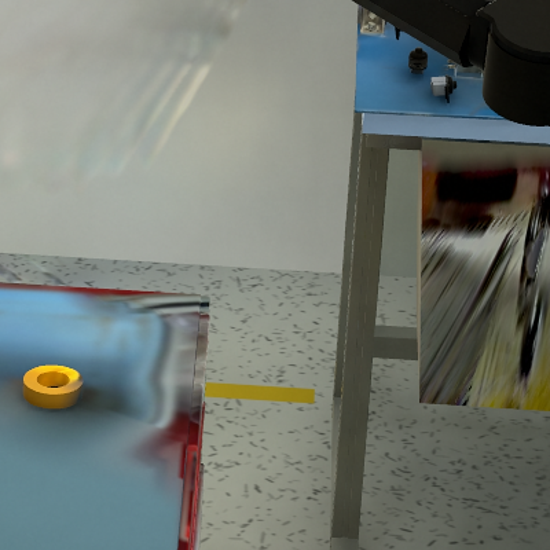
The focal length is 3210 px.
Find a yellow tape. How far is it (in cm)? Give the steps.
Position in the image: (65, 376)
Edges: (23, 387), (82, 387)
Apparent span = 82 - 23 = 59 px
True span ≈ 7.0 cm
Depth = focal length × true span / apparent span = 3210 × 7.0 / 59 = 380.8 cm
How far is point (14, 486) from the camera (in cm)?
367.9
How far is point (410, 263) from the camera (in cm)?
563.5
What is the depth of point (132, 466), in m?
3.727
